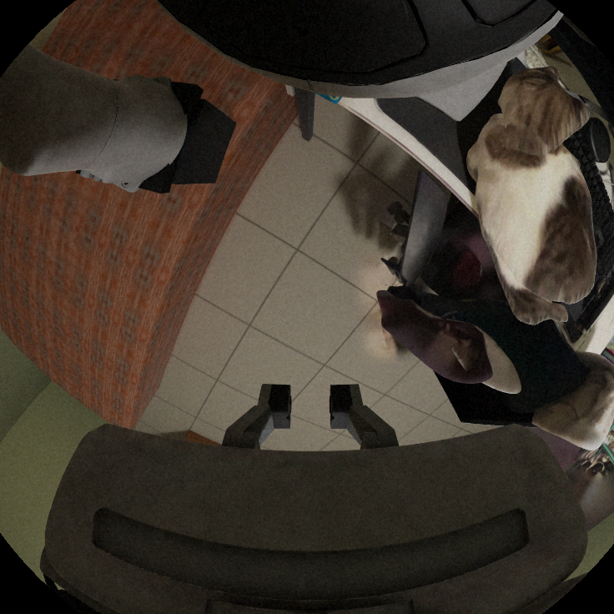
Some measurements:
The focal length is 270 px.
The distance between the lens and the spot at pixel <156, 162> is 285 mm.
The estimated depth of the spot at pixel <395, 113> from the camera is 293 mm.
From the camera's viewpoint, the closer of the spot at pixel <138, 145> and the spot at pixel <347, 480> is the spot at pixel <347, 480>.
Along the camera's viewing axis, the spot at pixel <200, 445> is 85 mm out.
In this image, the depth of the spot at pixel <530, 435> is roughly 74 mm.
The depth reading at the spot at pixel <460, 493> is 62 mm.
